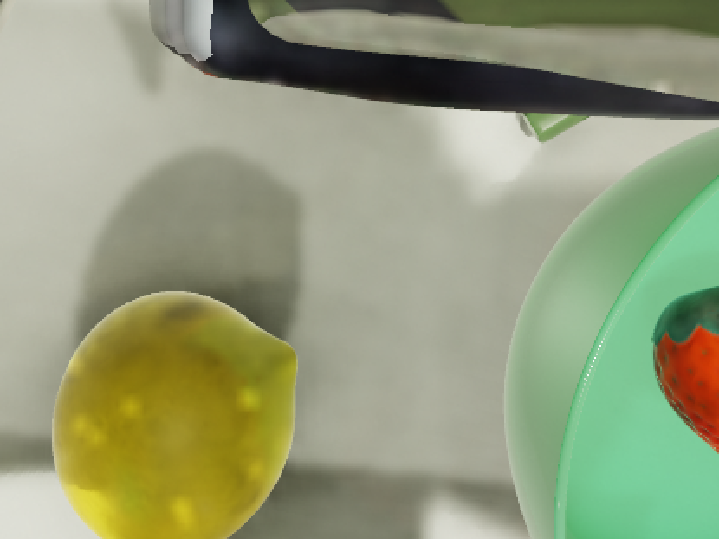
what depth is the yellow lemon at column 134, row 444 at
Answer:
7.6 inches
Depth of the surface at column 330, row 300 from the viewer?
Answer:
9.8 inches
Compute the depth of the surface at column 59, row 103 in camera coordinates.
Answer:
8.7 inches
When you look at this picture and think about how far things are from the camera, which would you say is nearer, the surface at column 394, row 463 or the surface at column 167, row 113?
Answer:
the surface at column 167, row 113
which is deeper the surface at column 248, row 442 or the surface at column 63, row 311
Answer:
the surface at column 63, row 311
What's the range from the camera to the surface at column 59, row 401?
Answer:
8.1 inches
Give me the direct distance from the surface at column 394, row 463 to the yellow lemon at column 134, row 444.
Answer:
3.7 inches
